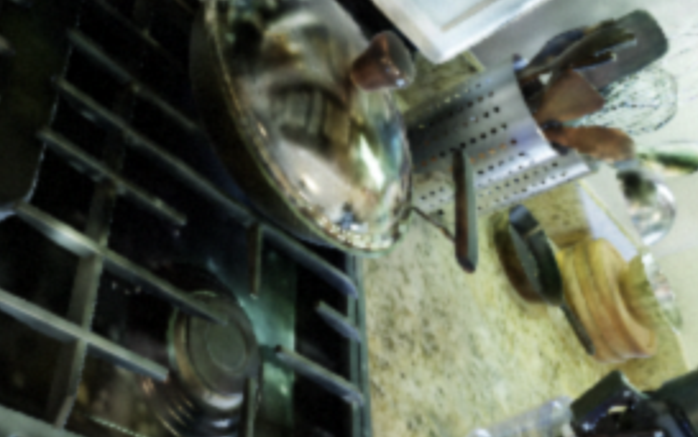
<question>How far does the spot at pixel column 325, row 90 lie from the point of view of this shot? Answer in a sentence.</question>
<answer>From the viewpoint of this photo, the spot at pixel column 325, row 90 is 558 millimeters away.</answer>
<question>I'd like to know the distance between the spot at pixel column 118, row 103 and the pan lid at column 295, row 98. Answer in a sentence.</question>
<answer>Going straight from the spot at pixel column 118, row 103 to the pan lid at column 295, row 98 covers 127 millimeters.</answer>
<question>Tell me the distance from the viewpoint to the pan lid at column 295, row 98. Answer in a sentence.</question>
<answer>The pan lid at column 295, row 98 appears at a camera distance of 533 millimeters.</answer>
